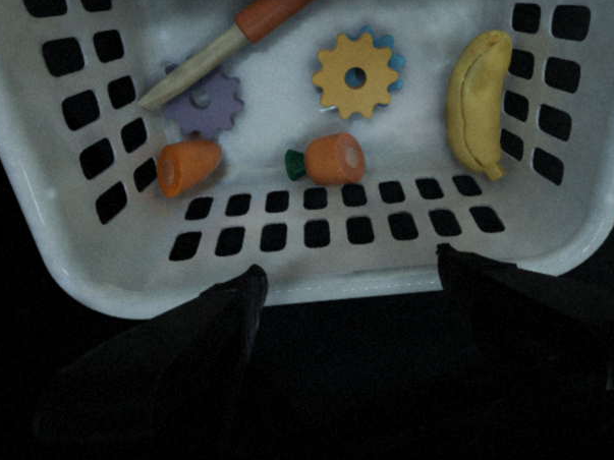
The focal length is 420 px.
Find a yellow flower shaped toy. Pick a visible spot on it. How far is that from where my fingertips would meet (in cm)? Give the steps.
Where the fingertips would meet: at (351, 265), depth ≈ 15.3 cm
Yellow flower shaped toy: at (331, 63), depth ≈ 25.1 cm
Ahead = object depth − fingertip depth = 25.1 − 15.3 = 9.8 cm
Right of the fingertips ≈ -1.0 cm
Down from the fingertips ≈ -10.1 cm
Straight-line distance = √(ahead² + right² + down²) = √(9.8² + (-1.0)² + (-10.1)²) = 14.1 cm
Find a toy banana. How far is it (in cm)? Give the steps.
Location: (461, 123)
Edge pixels: (473, 172), (480, 33)
Span in the image = √((480 − 473)² + (172 − 33)²) = 139 px
Real span ≈ 8.3 cm
Distance = focal length × real span ÷ span in the image = 420 × 8.3 ÷ 139 = 25.1 cm
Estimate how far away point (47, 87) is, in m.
0.183
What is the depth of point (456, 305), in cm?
14.1
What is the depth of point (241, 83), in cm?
27.1
